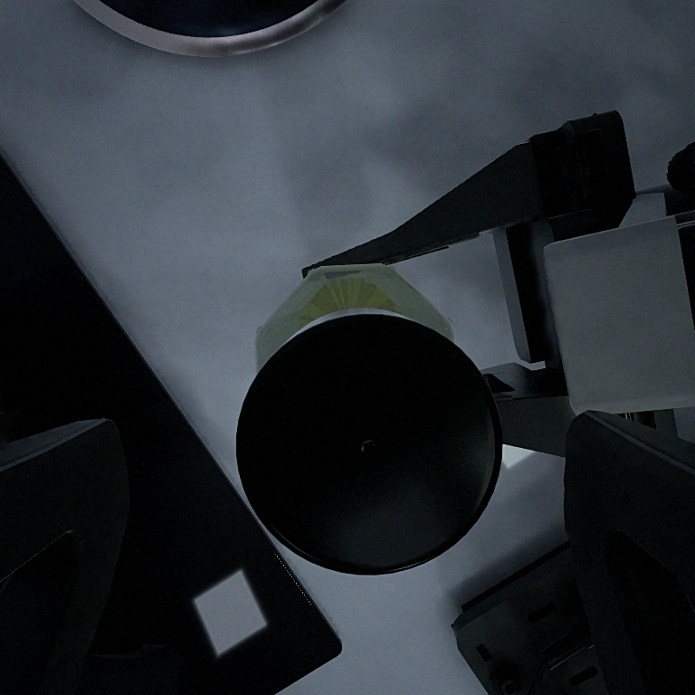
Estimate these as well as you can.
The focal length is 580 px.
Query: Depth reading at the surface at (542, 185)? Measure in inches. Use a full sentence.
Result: The surface at (542, 185) is at a depth of 7.1 in.
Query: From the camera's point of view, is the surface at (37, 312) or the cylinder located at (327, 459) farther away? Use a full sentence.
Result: Comparing how far the cylinder located at (327, 459) and the surface at (37, 312) are from the camera, the farther is the surface at (37, 312).
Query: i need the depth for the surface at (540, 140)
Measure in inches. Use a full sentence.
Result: Along the camera's viewing axis, the surface at (540, 140) is 7.1 in out.
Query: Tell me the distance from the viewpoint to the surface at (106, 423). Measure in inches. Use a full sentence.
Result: The photo places the surface at (106, 423) at a depth of 2.8 in.
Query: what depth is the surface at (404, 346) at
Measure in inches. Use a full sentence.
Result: The depth of the surface at (404, 346) is 2.5 in.
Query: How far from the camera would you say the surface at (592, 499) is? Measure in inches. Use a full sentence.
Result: Seen from the camera, the surface at (592, 499) lies at a depth of 2.6 in.
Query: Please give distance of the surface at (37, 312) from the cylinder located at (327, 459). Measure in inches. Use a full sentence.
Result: A straight line from the surface at (37, 312) to the cylinder located at (327, 459) would be 10.8 in long.
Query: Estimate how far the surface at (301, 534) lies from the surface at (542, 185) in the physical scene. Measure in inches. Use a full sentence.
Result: Between the surface at (542, 185) and the surface at (301, 534), the distance is 6.0 in.
